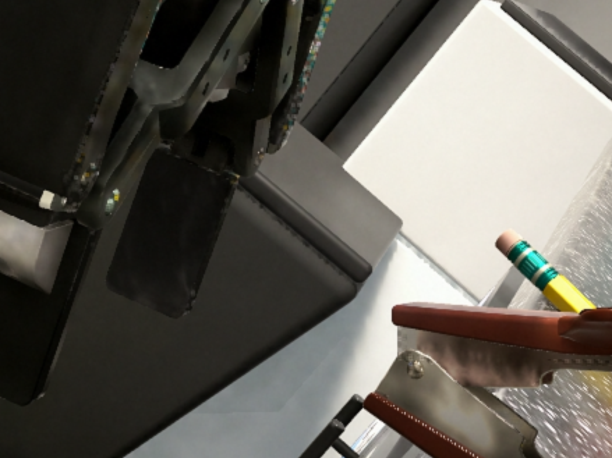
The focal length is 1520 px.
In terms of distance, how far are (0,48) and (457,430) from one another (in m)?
0.10

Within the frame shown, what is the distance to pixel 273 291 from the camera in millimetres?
1536

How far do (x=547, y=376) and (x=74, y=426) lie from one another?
4.572 feet

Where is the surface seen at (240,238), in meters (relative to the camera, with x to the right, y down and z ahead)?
(-0.066, 0.010, 1.532)

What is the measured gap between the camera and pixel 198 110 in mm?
290

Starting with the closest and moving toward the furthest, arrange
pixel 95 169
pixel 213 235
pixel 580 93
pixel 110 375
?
1. pixel 95 169
2. pixel 213 235
3. pixel 110 375
4. pixel 580 93

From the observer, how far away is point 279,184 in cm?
154.4

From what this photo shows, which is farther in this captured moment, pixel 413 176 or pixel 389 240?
pixel 413 176

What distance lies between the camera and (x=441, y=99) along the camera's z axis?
177.6 cm

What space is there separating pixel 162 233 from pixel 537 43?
1421 mm

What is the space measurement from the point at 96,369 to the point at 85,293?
0.08 meters

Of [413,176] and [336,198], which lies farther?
[413,176]

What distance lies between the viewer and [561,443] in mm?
301

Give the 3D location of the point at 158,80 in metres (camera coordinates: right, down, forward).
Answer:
(-0.027, -0.028, 0.282)

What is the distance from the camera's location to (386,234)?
5.529ft

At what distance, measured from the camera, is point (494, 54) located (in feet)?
5.76

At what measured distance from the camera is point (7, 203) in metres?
0.27
